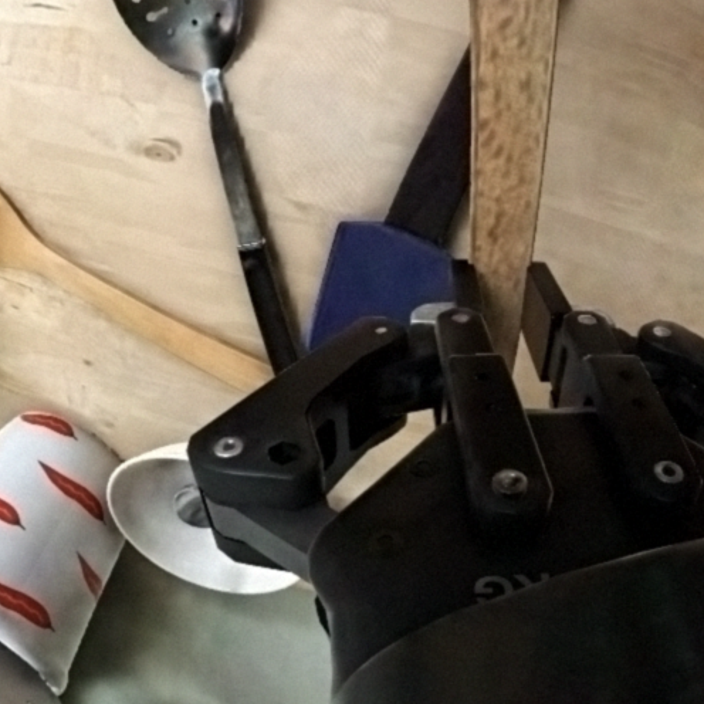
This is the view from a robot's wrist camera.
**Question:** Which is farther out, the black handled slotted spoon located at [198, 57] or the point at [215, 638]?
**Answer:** The point at [215, 638].

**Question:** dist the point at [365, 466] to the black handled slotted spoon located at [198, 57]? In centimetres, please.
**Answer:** Approx. 26.6 cm.

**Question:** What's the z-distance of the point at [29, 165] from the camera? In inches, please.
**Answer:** Approx. 10.5 in.

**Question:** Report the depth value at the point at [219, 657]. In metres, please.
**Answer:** Approx. 0.377 m.

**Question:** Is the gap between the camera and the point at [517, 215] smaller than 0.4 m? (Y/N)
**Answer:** Y.

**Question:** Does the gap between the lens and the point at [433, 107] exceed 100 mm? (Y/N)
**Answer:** Y.

